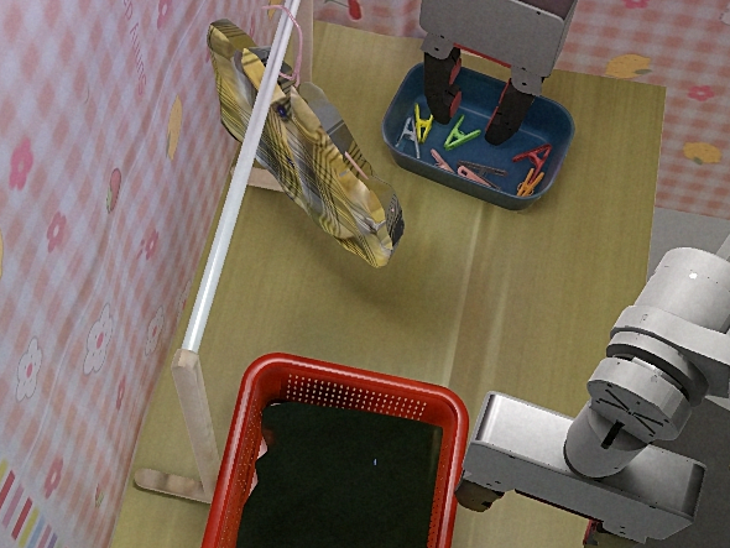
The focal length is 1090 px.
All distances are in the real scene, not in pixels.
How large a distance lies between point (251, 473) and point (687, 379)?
743mm

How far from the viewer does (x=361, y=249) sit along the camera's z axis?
4.144 feet

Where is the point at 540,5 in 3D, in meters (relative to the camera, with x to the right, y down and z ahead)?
(0.201, -0.308, 1.245)

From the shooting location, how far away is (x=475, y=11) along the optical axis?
1.291 meters

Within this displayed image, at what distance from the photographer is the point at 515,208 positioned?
4.827 feet

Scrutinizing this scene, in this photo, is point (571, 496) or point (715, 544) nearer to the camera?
point (571, 496)

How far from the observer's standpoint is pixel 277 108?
3.835 feet

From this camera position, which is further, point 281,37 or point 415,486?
point 415,486

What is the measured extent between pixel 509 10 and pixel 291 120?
301mm

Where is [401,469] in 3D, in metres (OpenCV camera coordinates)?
(0.043, 0.229, 1.271)

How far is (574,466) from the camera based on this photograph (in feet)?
2.641

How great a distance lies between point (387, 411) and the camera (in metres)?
1.307

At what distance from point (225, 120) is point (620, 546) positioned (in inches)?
27.78

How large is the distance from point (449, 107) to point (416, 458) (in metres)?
0.495

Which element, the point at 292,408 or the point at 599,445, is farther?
the point at 292,408

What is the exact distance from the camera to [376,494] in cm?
125.0

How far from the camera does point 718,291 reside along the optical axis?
2.182 feet
